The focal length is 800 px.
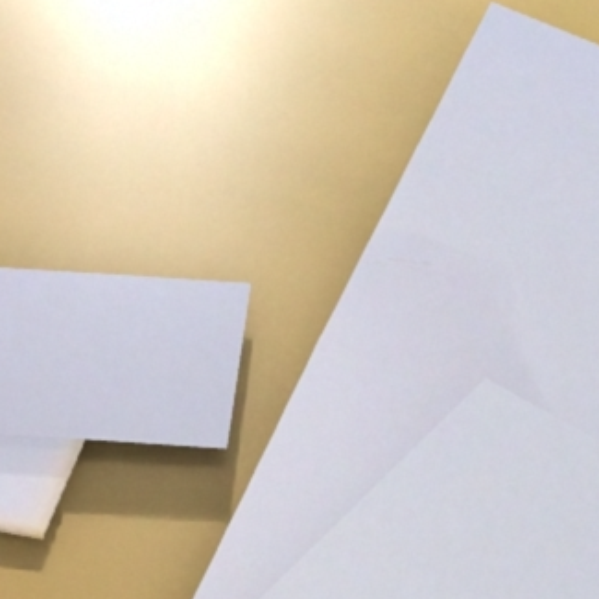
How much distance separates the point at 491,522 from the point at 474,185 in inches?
3.44

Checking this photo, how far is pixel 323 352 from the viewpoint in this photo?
131 millimetres

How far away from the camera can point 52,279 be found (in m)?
0.14

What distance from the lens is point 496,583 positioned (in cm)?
9.7

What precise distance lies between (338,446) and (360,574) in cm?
2.5

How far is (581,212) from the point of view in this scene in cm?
17.6

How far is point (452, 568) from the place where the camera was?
0.10m

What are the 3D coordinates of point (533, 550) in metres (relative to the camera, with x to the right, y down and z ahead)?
(0.031, 0.033, 0.102)

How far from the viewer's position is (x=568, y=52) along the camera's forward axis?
0.22 metres

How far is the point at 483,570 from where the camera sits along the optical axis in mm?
98

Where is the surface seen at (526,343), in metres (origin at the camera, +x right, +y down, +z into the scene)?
(0.040, 0.008, 0.141)

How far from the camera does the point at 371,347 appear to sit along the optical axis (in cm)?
13.4

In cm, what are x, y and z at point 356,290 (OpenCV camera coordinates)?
(1.0, -0.1, 14.3)

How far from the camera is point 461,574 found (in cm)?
9.7

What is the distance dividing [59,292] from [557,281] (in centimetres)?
9.1
